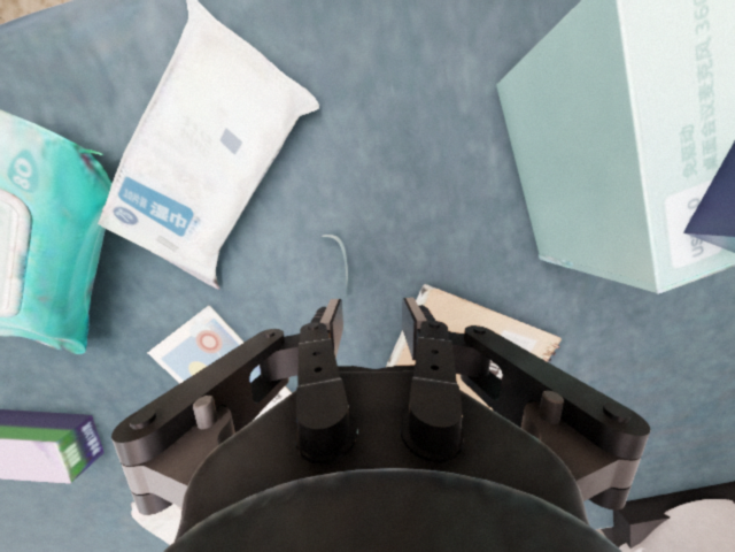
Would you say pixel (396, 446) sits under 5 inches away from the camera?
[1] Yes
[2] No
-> 1
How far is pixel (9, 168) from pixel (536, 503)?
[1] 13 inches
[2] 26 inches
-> 1
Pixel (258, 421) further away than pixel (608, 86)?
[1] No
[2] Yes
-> 1
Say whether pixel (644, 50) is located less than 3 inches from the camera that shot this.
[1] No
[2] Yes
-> 1
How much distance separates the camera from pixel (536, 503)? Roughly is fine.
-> 1 inch
